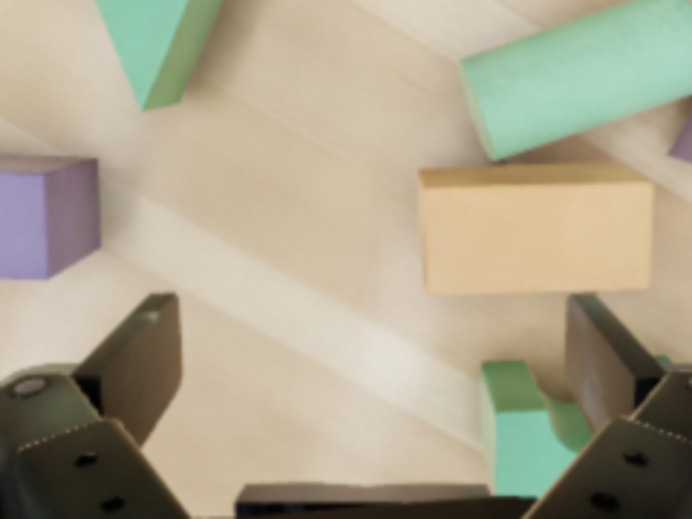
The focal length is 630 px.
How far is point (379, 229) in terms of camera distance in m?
0.247

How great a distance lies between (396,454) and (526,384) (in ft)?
0.220

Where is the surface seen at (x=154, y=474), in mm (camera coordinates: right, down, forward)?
(-20, 22, 74)

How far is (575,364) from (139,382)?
86mm

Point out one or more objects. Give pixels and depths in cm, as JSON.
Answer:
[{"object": "orange block", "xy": [601, 246], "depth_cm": 20.4}, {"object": "small green cylinder block", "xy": [566, 93], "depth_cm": 18.9}]

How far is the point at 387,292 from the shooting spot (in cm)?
25.5

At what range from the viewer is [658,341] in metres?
0.253

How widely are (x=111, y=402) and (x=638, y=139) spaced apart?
0.665 ft

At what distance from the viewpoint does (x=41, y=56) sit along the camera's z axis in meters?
0.236

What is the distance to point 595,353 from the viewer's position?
12.0cm

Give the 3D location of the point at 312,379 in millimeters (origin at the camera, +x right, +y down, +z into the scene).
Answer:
(-12, 46, 269)

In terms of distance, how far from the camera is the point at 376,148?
0.237m

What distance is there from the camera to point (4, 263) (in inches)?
8.71

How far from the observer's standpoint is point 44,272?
8.71 inches
